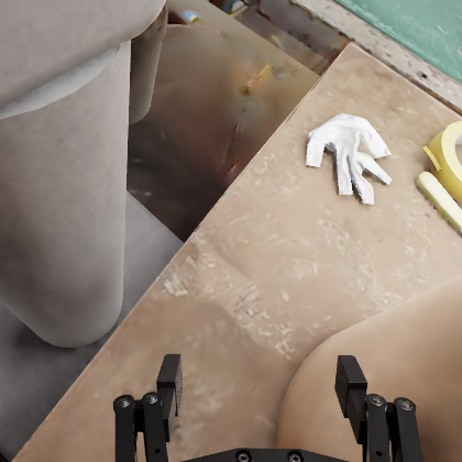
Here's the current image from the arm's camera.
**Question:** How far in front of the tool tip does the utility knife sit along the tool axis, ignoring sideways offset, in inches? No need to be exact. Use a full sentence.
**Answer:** The axial distance from the jaws to the utility knife is 11 in.

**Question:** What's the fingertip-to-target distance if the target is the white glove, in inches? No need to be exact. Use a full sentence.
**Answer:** The Euclidean distance from the gripper fingertips to the white glove is 13 in.

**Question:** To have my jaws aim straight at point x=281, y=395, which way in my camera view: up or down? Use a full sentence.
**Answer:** The gripper, to aim squarely at point x=281, y=395, must move in the image down.

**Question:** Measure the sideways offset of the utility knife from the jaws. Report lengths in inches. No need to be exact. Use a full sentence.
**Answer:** Seen from the wrist camera, the utility knife is offset from the fingertips by 9 in to the right.

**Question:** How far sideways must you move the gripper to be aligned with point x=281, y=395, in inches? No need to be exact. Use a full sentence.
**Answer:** Taken left-right from the claw, point x=281, y=395 is located 1 in to the right.

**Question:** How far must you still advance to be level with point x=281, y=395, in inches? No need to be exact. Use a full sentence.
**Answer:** In the gripper's forward direction, the gap from the tips to point x=281, y=395 measures 4 in.

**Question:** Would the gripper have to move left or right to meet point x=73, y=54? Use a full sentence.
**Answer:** Relative to the gripper, point x=73, y=54 is on the left.

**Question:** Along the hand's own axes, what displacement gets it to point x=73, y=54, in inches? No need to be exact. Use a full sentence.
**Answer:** In the end effector's frame, the offset from the fingertips to point x=73, y=54 is 3 in to the left, 5 in up and 2 in forward.

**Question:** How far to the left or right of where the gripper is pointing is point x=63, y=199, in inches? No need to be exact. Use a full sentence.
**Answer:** The TCP must translate sideways to align with point x=63, y=199, by 5 in to the left.

